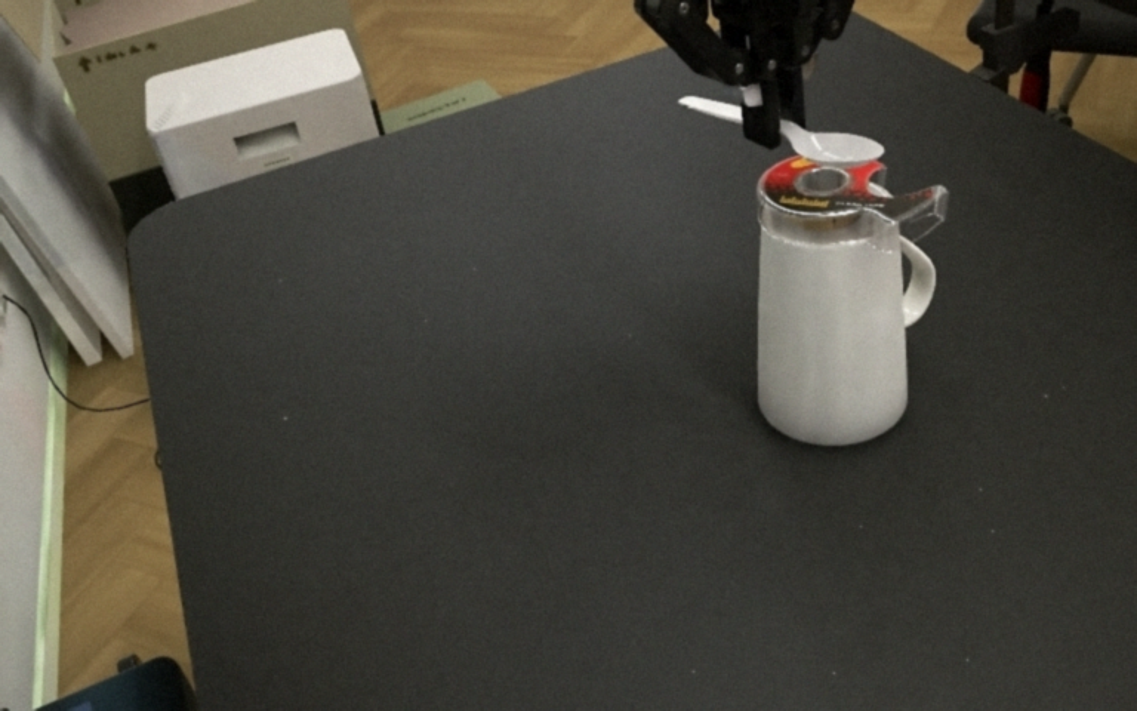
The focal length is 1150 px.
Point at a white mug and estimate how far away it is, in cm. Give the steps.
Position in the image: (828, 353)
Edge pixels: (758, 333), (905, 348)
Span in pixels = √((905 − 758)² + (348 − 333)²) = 148 px
True span ≈ 7.9 cm
Distance = focal length × true span ÷ span in pixels = 1150 × 7.9 ÷ 148 = 61.4 cm
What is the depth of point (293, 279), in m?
0.869
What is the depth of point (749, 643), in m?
0.547
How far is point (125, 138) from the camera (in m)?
2.165
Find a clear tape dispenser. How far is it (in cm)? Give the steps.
Position in the image: (823, 212)
Edge pixels: (756, 196), (945, 212)
Span in pixels = √((945 − 756)² + (212 − 196)²) = 190 px
True span ≈ 9.2 cm
Distance = focal length × true span ÷ span in pixels = 1150 × 9.2 ÷ 190 = 55.7 cm
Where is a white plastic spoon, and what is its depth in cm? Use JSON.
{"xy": [865, 153], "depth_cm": 54.5}
